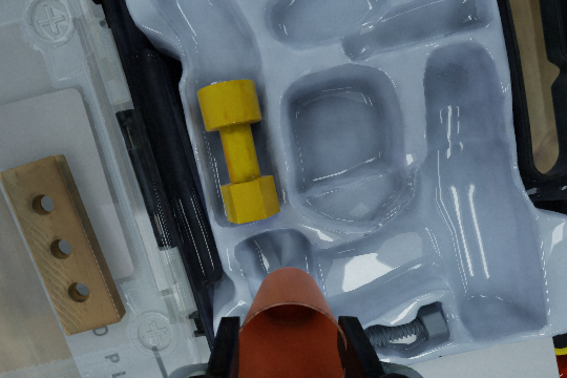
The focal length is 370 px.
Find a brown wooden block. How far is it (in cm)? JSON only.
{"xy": [63, 194], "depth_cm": 22.5}
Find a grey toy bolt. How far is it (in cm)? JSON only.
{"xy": [433, 319], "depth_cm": 19.7}
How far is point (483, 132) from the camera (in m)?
0.20
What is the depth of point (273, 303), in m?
0.13
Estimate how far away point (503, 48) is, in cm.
18.2
